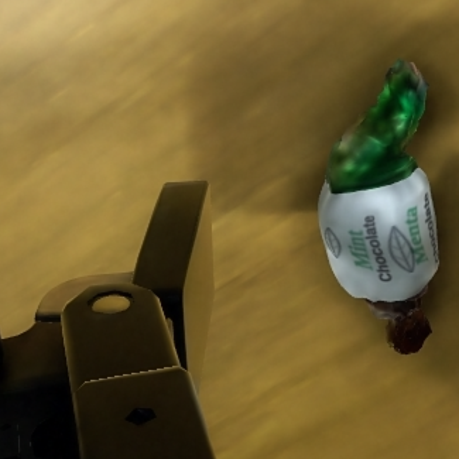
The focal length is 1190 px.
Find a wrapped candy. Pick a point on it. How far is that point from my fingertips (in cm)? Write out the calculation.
Where the fingertips would meet: pixel (345, 233), depth ≈ 19.0 cm
Wrapped candy: pixel (383, 237), depth ≈ 19.7 cm
Forward = object depth − fingertip depth = 19.7 − 19.0 = 0.7 cm
Right of the fingertips ≈ 0.6 cm
Down from the fingertips ≈ 0.2 cm
Straight-line distance = √(forward² + right² + down²) = √(0.7² + 0.6² + 0.2²) = 0.9 cm
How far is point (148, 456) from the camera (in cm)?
10.7
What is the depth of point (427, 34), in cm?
20.4
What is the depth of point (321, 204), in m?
0.202
